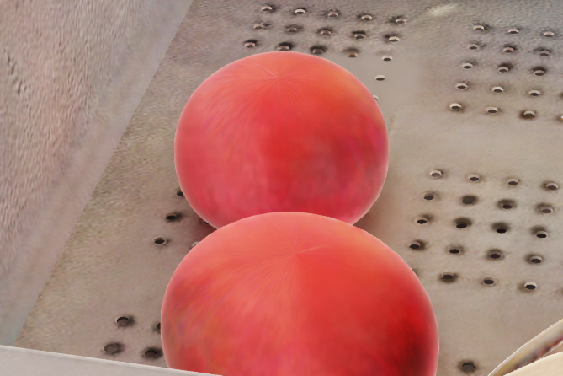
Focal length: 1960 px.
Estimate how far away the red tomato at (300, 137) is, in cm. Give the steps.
Physical span ≈ 6.5 cm
Endpoints: (174, 142), (387, 135)
Span in the image = √((387 − 174)² + (142 − 135)²) = 213 px
Depth = focal length × physical span ÷ span in the image = 1960 × 6.5 ÷ 213 = 59.8 cm
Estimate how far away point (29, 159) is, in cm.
61.1
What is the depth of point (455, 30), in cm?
70.3
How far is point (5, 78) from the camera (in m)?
0.59
